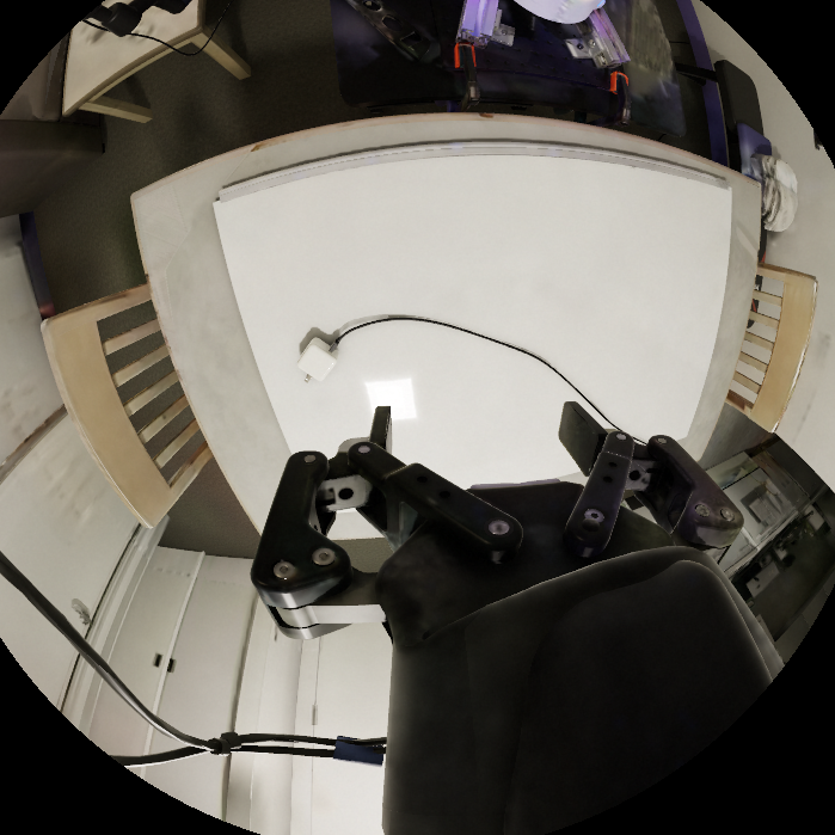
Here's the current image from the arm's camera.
Which side would I find the phone charger seen at (x=317, y=360) on relative to my fingers, left or right? Left.
fingers to the point at (x=578, y=309) how far 0.380 m.
fingertips—the point at (x=505, y=385) distance? 0.356 m.
Robot self-check: advance 0.15 m in gripper direction; still short of the phone charger seen at (x=317, y=360)? Yes.
